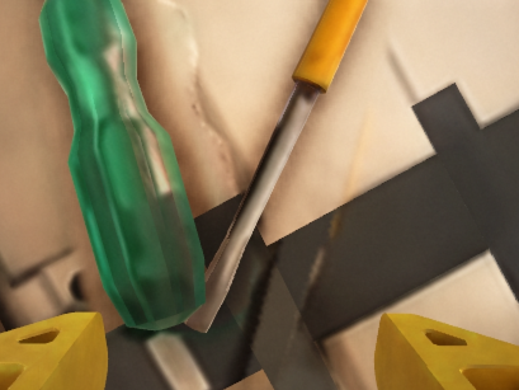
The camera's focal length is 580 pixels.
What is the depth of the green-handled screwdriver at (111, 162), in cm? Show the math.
Real size: about 2.5 cm
Edges: (71, 174), (172, 145)
Size in pixels = sqrt((172 - 71)^2 + (174 - 145)^2) = 105 px
Distance from the camera = focal length * real size / size in pixels = 580 * 2.5 / 105 = 13.8 cm
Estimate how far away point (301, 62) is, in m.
0.150
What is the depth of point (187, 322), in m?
0.150
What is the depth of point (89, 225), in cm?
13.7
